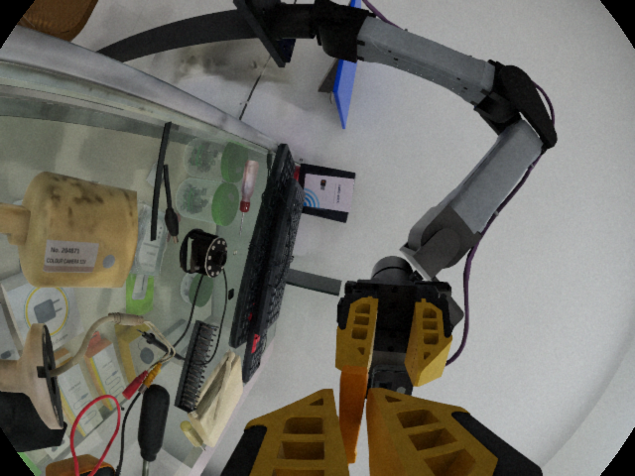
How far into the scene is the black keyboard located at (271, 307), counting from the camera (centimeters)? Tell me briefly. About 50.5 cm from the camera.
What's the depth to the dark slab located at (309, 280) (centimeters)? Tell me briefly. I'd estimate 67.1 cm.
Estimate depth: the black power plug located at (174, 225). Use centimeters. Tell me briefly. The black power plug located at (174, 225) sits about 23.0 cm away.
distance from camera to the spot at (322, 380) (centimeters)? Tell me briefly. Roughly 88.9 cm from the viewpoint.
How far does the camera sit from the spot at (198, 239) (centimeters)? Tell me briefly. The depth is 27.2 cm.
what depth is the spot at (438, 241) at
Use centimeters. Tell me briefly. It's 25.5 cm away.
